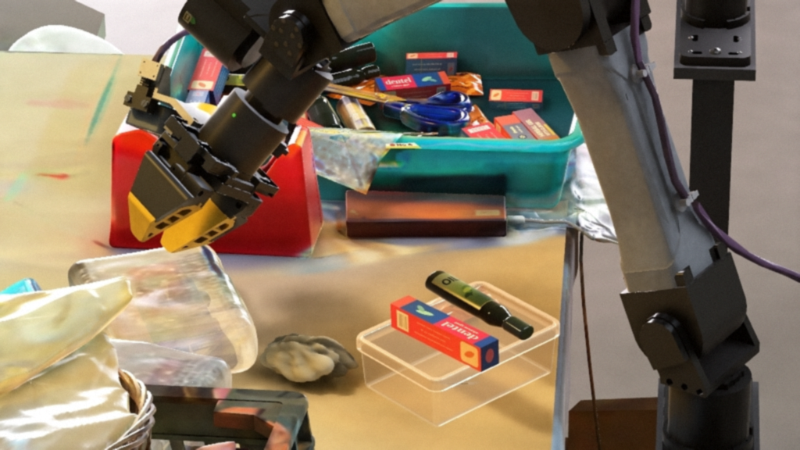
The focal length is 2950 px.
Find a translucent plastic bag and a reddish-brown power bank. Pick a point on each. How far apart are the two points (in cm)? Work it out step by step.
Translucent plastic bag: at (361, 151), depth ≈ 263.1 cm
Reddish-brown power bank: at (393, 220), depth ≈ 262.2 cm
Gap in the image plane ≈ 6.8 cm
Depth gap = 263.1 − 262.2 = 0.9 cm
Distance = √(gap in the image plane² + depth gap²) = √(6.8² + 0.9²) = 6.9 cm
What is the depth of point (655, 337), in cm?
219.8
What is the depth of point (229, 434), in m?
2.012
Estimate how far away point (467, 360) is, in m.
2.335
